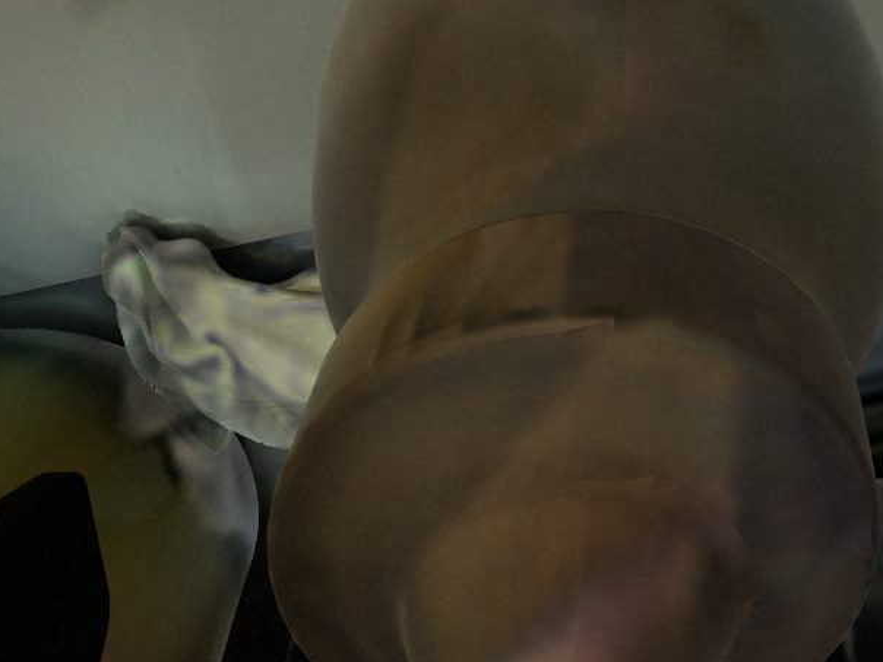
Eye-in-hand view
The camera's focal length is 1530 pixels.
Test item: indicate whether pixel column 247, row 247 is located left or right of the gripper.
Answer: Left
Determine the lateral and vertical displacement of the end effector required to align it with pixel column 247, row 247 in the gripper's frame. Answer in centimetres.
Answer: 8.0 centimetres left, then 10.1 centimetres down
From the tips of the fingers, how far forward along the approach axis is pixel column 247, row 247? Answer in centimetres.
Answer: 20.5 centimetres
